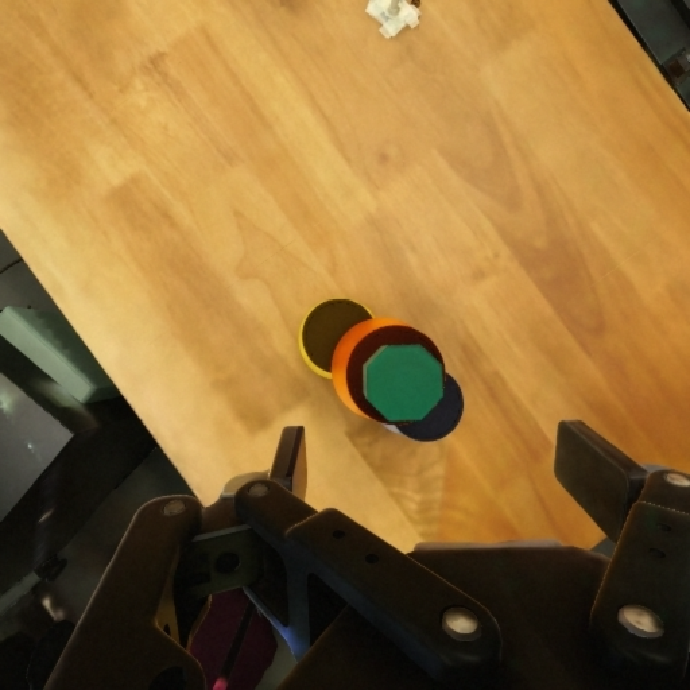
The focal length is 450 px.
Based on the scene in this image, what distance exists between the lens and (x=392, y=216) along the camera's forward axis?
42.9 cm

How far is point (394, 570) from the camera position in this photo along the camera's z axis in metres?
0.075

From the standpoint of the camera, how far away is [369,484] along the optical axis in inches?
16.75

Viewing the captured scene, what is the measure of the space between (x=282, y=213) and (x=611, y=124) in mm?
327

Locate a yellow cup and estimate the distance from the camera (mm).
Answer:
[332,318], 343 mm

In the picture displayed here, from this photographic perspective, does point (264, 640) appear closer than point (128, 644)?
No

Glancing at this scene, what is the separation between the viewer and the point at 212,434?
1.393 ft

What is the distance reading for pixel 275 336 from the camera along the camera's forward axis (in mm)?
426

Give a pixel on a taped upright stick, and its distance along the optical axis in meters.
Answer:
(399, 12), 0.427 meters

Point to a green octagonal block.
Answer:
(410, 372)

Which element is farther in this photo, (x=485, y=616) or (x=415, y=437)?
(x=415, y=437)

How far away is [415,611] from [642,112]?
52.7 cm

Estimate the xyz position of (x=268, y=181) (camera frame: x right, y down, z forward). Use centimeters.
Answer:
(-7.2, -15.6, 42.8)

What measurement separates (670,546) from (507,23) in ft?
1.648

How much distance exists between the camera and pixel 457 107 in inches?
16.94

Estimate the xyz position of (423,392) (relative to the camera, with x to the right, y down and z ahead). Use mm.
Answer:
(39, 23, 221)

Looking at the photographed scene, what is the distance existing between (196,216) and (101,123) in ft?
0.413

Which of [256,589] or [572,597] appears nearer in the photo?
[572,597]

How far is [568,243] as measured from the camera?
430 mm

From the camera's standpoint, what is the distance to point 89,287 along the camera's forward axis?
16.73 inches
